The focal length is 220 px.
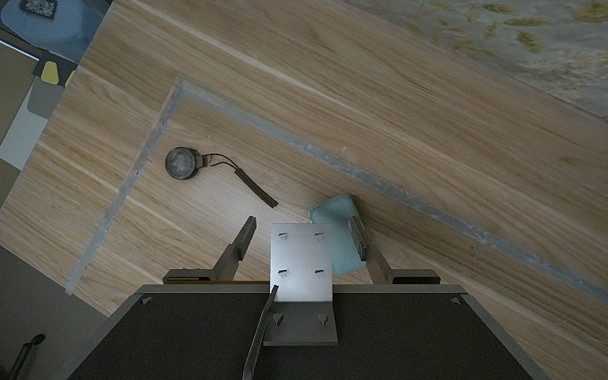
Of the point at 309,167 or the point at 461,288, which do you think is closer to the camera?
the point at 461,288

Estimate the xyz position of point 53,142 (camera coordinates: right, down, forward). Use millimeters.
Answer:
(-505, -97, 440)

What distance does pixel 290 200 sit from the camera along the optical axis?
39.7 centimetres

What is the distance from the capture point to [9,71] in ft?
3.614

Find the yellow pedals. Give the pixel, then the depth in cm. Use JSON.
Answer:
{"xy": [54, 74], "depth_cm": 115.2}

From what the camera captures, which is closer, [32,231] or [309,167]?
[309,167]

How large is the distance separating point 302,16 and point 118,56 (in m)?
0.373

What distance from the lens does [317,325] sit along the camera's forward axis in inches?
3.34

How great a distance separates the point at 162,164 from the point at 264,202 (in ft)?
0.702

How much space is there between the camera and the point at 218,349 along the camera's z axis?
0.256 feet

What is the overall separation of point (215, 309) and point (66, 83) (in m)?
1.715

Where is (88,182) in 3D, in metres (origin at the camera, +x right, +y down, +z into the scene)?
(-0.426, -0.015, 0.431)

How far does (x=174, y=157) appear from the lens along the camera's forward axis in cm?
40.0

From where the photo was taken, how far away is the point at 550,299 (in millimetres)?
356

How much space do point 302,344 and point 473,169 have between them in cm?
42.3

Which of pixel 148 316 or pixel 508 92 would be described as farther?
pixel 508 92

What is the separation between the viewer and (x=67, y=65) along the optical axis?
1.155 meters

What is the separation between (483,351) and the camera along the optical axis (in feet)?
0.254
